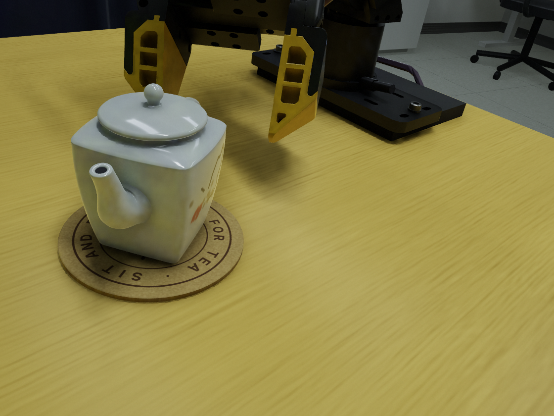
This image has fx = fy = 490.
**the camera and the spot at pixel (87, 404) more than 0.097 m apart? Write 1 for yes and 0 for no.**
1

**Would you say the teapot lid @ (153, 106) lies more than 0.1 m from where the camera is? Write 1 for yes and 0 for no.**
1

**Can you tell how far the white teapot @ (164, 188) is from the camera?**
0.221 m

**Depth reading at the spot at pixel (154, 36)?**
0.307 m

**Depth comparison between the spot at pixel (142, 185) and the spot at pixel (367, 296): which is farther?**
the spot at pixel (367, 296)

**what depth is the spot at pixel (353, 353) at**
0.228 m

